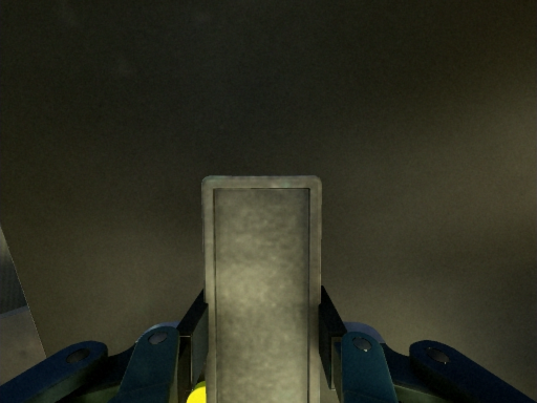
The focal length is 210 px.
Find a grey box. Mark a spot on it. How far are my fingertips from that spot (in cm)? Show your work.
Where the fingertips would meet: pixel (263, 301), depth: about 11.2 cm
Grey box: pixel (248, 212), depth: about 9.0 cm
Ahead = object depth - fingertip depth = 9.0 - 11.2 = -2.2 cm
Right of the fingertips: about -0.6 cm
Down from the fingertips: about -4.8 cm
Straight-line distance = sqrt(ahead^2 + right^2 + down^2) = sqrt((-2.2)^2 + (-0.6)^2 + (-4.8)^2) = 5.3 cm
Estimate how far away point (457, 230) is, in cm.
19.5
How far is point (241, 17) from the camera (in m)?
0.19
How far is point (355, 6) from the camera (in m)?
0.19
